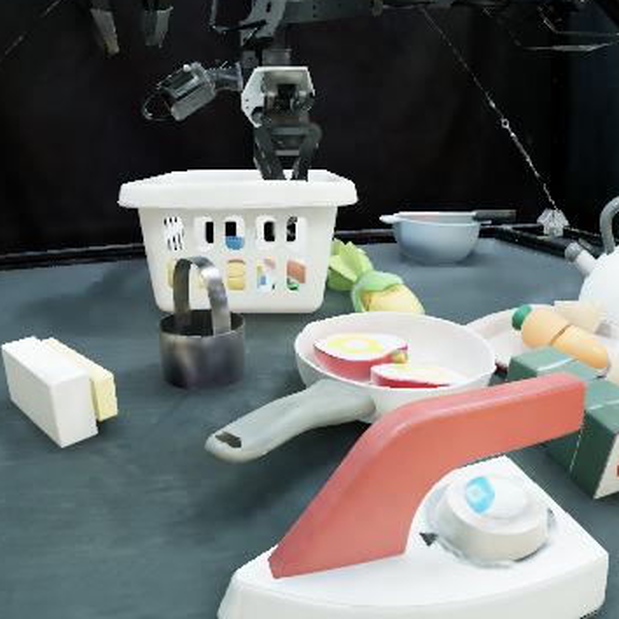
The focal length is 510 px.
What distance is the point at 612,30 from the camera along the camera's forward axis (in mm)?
696

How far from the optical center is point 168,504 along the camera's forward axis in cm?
19.5

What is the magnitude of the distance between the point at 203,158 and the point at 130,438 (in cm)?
50.4

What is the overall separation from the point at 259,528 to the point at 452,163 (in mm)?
759

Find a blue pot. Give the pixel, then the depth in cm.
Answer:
(408, 238), 63.9 cm

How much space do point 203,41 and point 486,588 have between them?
27.01 inches

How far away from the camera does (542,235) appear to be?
0.91 m

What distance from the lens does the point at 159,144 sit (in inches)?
24.91

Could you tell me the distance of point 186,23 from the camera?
595mm

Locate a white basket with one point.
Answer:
(287, 200)

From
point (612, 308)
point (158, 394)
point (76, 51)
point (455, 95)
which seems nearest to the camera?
point (158, 394)

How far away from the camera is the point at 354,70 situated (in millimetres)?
705

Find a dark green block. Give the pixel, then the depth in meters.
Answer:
[612, 465], 0.189 meters

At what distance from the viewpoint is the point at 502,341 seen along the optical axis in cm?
37.7

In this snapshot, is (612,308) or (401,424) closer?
(401,424)

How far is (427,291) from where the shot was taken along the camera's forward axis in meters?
0.52

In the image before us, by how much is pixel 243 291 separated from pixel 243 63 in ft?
0.69

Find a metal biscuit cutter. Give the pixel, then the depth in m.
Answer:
(212,359), 0.293 m

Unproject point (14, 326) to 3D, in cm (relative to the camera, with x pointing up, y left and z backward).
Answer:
(-1.7, 25.3, -38.6)

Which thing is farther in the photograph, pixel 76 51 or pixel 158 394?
pixel 76 51

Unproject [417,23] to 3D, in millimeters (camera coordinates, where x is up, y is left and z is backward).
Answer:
(457, -187, -720)
